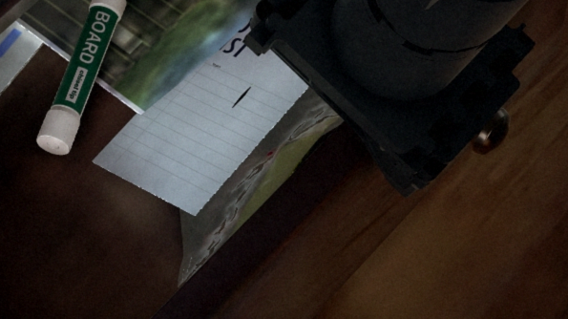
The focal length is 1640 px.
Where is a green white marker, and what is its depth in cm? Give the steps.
Location: (82, 70)
Endpoints: (67, 65), (96, 77)
Size in pixels = √((96 - 67)² + (77 - 65)²) = 31 px
Physical size ≈ 1.5 cm
Depth = focal length · physical size / size in pixels = 1640 · 1.5 / 31 = 79.4 cm
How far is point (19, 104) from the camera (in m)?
0.842
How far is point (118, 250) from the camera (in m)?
0.792
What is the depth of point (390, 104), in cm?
65.0
